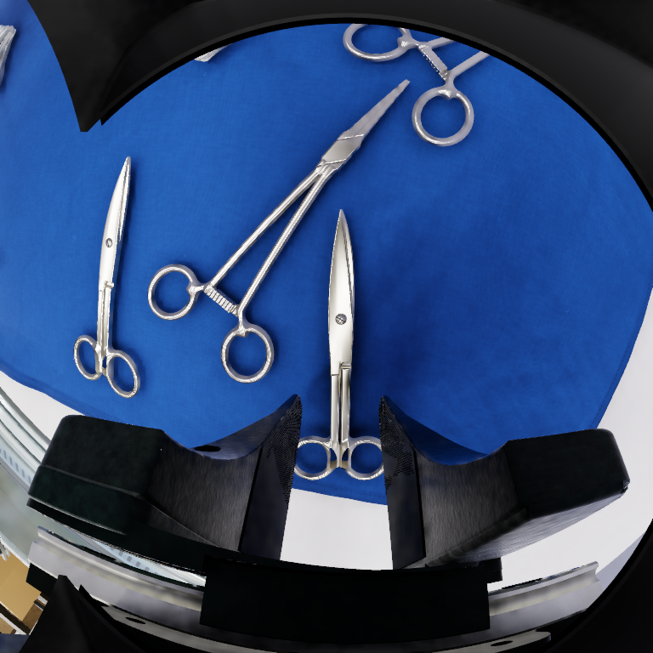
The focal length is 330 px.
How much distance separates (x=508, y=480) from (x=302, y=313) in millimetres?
124

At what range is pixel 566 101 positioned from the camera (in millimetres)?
10

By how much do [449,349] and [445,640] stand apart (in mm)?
138

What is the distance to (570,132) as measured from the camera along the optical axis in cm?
11.2

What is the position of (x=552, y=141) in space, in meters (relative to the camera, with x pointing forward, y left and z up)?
(0.115, -0.109, 0.089)

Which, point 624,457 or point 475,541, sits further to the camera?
point 624,457

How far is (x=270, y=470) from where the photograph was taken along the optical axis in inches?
3.62

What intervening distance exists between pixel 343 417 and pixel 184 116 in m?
0.166

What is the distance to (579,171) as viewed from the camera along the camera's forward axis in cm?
11.8

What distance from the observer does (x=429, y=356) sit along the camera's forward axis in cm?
15.2

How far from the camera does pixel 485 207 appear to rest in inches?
5.09

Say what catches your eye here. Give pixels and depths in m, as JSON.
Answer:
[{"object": "silver curved scissors", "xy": [115, 241], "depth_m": 0.138}, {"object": "silver clamp", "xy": [338, 156], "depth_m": 0.123}]

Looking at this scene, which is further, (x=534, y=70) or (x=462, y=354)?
(x=462, y=354)

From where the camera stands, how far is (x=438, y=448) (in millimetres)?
80

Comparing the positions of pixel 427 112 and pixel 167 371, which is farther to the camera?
pixel 167 371

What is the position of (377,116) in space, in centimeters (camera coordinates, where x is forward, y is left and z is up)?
(11.7, -2.1, 8.7)

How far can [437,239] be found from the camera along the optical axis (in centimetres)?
13.5

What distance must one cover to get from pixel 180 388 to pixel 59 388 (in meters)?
0.108
